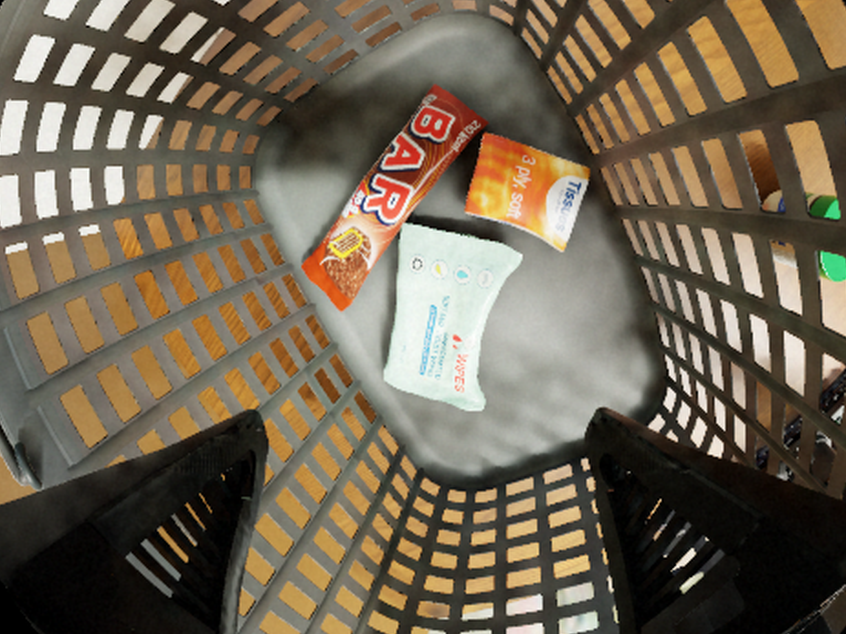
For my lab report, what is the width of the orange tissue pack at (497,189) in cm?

6.8 cm

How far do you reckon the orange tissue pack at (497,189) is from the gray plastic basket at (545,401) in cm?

17.4 cm

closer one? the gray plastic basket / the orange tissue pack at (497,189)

the orange tissue pack

